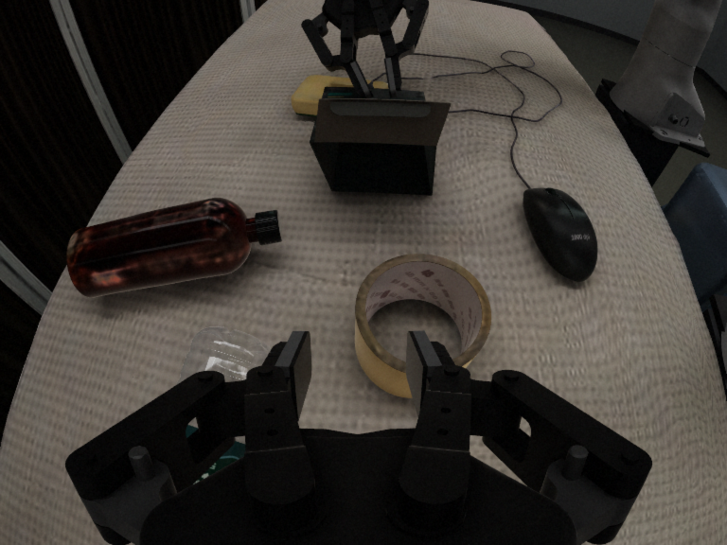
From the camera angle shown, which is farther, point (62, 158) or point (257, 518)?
point (62, 158)

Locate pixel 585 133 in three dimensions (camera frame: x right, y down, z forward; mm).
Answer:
(326, -204, 456)

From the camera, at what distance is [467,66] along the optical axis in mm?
549

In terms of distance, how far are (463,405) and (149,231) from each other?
0.268m

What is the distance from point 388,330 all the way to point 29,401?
0.346 m

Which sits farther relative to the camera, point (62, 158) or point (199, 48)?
point (199, 48)

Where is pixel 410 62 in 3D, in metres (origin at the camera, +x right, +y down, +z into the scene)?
(0.077, -0.346, 0.547)

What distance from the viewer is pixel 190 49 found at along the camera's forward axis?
807 millimetres

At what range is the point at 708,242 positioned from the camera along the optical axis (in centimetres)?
40.5

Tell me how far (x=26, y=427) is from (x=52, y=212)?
0.493 metres

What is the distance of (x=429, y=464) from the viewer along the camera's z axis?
0.061 meters

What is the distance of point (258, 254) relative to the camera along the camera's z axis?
329 mm

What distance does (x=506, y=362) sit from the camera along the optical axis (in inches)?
10.76

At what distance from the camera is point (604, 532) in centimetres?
6.0

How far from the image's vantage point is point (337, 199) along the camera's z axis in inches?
14.43

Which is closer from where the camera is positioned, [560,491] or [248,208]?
[560,491]

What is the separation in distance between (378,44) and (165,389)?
0.631 meters
